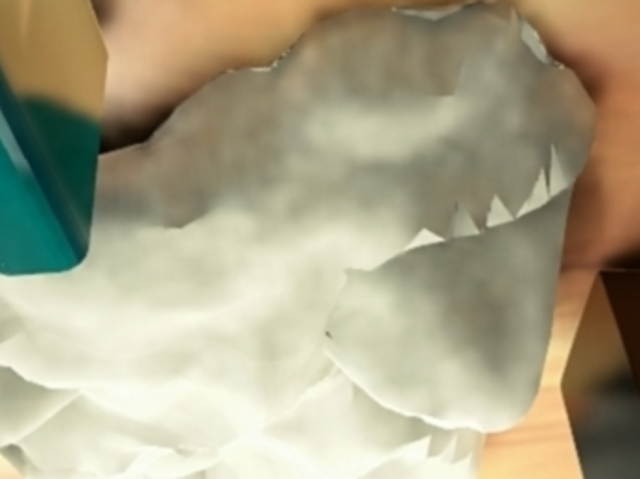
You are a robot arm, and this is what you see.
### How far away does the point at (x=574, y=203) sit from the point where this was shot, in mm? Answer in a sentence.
The point at (x=574, y=203) has a depth from the camera of 118 millimetres.

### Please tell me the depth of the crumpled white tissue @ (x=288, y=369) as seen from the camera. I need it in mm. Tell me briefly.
The depth of the crumpled white tissue @ (x=288, y=369) is 121 millimetres.

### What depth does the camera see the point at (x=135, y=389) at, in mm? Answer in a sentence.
From the lens, the point at (x=135, y=389) is about 125 millimetres away.

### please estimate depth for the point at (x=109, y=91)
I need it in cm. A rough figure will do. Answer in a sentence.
Relative to the camera, the point at (x=109, y=91) sits at a depth of 10 centimetres.

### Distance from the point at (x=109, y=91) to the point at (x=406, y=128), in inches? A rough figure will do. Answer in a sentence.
The vector from the point at (x=406, y=128) to the point at (x=109, y=91) has a length of 1 inch.

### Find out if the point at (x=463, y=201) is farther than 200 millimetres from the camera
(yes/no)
no

